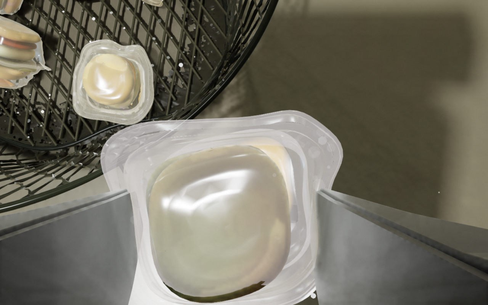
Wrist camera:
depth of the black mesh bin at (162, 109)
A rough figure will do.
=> 10 inches
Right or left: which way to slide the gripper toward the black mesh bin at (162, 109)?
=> left
